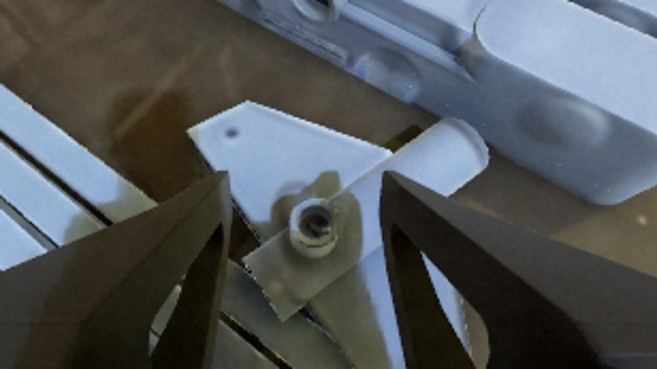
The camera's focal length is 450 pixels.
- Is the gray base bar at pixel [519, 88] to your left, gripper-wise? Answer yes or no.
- no
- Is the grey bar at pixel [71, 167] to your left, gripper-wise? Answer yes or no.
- yes
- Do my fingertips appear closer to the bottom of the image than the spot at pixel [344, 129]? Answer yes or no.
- yes
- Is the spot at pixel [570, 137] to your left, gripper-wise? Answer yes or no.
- no
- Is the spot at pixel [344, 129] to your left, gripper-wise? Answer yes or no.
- no
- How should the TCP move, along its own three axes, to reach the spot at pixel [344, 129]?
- right: 18 mm, down: 15 mm, forward: 65 mm
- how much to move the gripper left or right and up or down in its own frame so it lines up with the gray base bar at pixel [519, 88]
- right: 70 mm, up: 14 mm
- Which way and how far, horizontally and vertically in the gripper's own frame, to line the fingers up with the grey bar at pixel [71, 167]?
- left: 83 mm, down: 17 mm
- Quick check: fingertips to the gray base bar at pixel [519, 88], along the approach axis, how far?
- about 37 mm
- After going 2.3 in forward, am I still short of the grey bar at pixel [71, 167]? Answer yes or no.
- no
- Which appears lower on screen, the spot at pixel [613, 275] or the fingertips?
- the spot at pixel [613, 275]
